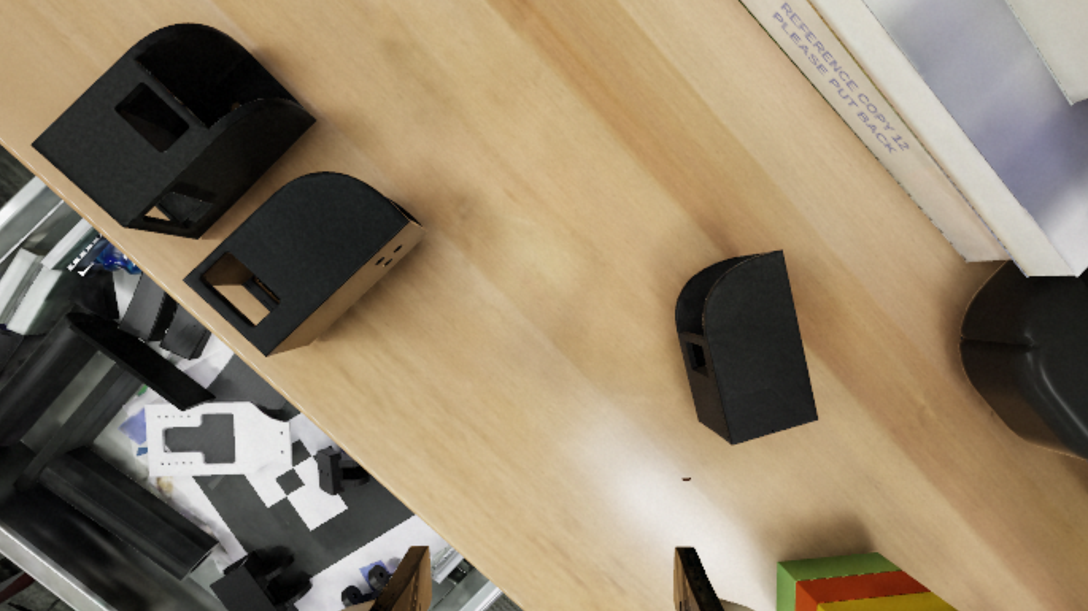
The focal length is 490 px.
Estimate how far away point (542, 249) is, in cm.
25.6
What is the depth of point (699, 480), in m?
0.275
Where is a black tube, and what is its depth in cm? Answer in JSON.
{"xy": [107, 399], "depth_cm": 43.1}
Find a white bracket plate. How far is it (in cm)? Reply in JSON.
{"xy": [259, 448], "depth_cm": 46.9}
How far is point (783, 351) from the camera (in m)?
0.227
